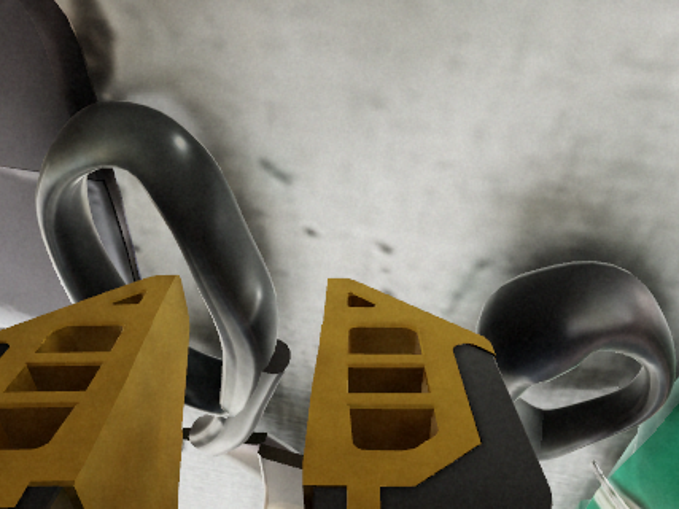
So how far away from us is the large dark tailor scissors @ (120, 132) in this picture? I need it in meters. 0.136 meters from the camera.
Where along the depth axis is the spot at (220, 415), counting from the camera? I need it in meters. 0.196 meters from the camera.
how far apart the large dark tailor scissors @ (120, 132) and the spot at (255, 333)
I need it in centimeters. Roughly 5.1 centimeters in a straight line.
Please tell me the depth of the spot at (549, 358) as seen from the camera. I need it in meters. Roughly 0.143 meters from the viewpoint.
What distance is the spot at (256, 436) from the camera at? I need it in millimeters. Maybe 217 millimeters.
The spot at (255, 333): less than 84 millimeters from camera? no
